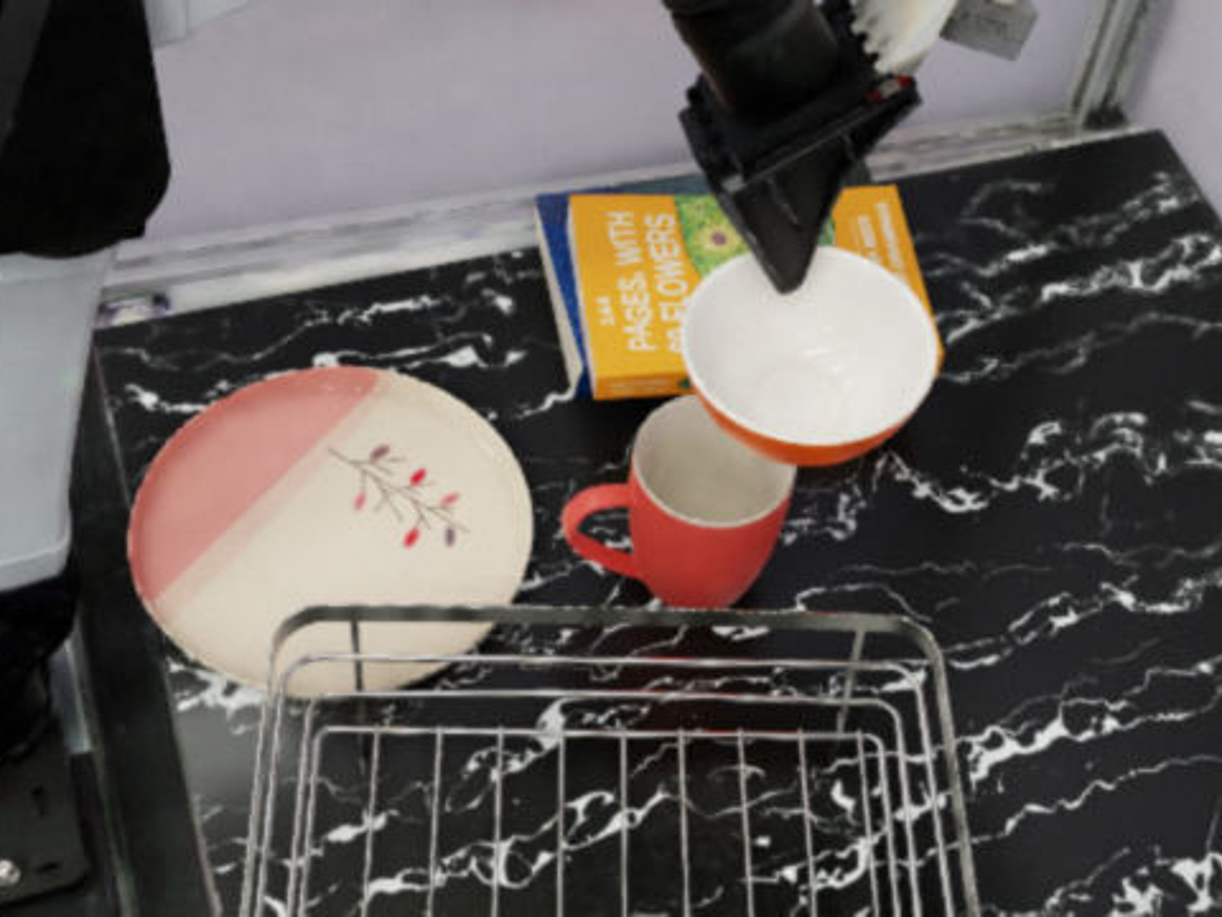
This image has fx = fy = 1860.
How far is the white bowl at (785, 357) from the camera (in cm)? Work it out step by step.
Real span ≈ 11.7 cm
Edges: (684, 369), (936, 343)
Apparent span = √((936 - 684)² + (369 - 343)²) = 253 px
Distance from the camera = focal length · real span / apparent span = 1860 · 11.7 / 253 = 86.0 cm
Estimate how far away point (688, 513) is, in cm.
101.7
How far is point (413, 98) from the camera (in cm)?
110.9
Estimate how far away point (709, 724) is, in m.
0.956
